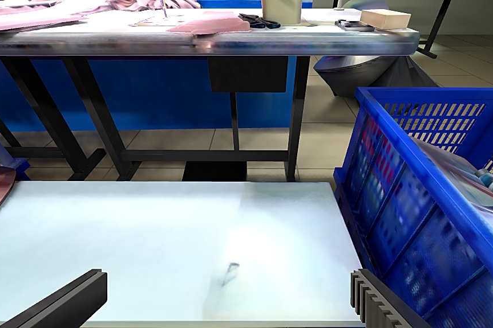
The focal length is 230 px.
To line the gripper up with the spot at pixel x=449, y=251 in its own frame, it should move 29.1 cm right and 8.5 cm down.
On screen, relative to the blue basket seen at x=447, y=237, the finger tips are lower.
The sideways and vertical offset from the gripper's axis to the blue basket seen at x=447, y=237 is 29.2 cm right and 6.6 cm down.
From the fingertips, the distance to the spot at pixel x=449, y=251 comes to 39.5 cm.
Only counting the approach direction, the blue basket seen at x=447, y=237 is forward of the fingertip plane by 25.6 cm.
